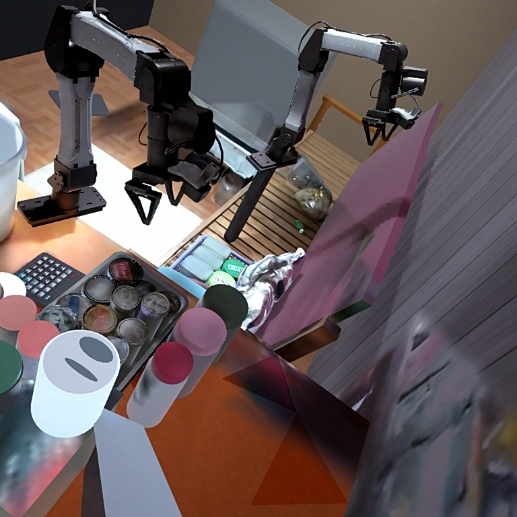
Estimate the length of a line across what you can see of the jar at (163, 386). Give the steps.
Real span ≈ 7.0 cm
Opposite edges: (142, 374), (177, 394)
Span in pixels = √((177 - 142)² + (394 - 374)²) = 40 px
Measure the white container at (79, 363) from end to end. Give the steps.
Real span ≈ 14.5 cm
Opposite edges: (49, 434), (93, 331)
Span in pixels = √((93 - 49)² + (434 - 331)²) = 112 px
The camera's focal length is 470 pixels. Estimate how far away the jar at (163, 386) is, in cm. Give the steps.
Depth = focal length × real span / span in pixels = 470 × 7.0 / 40 = 82.2 cm
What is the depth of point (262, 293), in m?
1.49
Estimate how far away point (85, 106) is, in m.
0.95
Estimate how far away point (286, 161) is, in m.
1.70
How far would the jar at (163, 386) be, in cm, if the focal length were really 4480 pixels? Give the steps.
Depth = focal length × real span / span in pixels = 4480 × 7.0 / 40 = 784.0 cm
